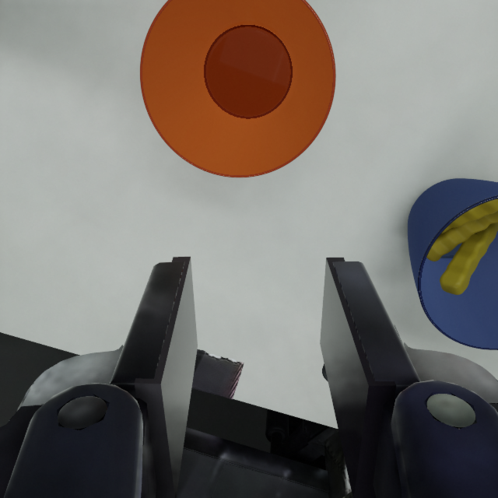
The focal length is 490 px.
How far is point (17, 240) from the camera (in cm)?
31.4
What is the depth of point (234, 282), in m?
0.32
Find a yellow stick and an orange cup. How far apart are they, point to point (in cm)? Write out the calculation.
Yellow stick: at (473, 247), depth ≈ 27.0 cm
Orange cup: at (239, 83), depth ≈ 26.8 cm
Offset in the image plane ≈ 15.6 cm
Depth offset = 27.0 − 26.8 = 0.2 cm
Straight-line distance = √(offset in the image plane² + depth offset²) = √(15.6² + 0.2²) = 15.6 cm
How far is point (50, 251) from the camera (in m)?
0.32
